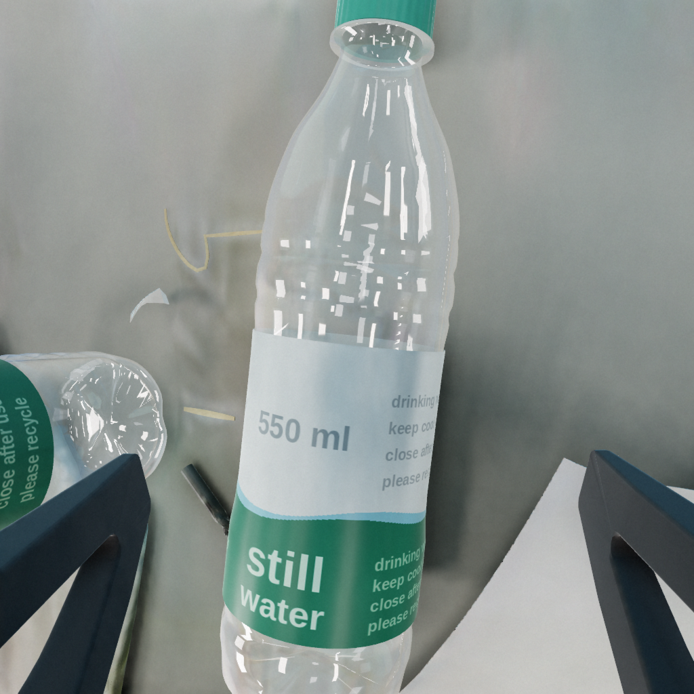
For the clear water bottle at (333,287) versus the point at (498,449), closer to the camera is the clear water bottle at (333,287).
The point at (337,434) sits 16 cm from the camera.
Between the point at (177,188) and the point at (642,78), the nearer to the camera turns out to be the point at (642,78).
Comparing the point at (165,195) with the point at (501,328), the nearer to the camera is the point at (501,328).
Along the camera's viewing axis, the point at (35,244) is 28 cm out.
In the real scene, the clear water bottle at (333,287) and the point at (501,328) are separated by 7 cm, point to point.
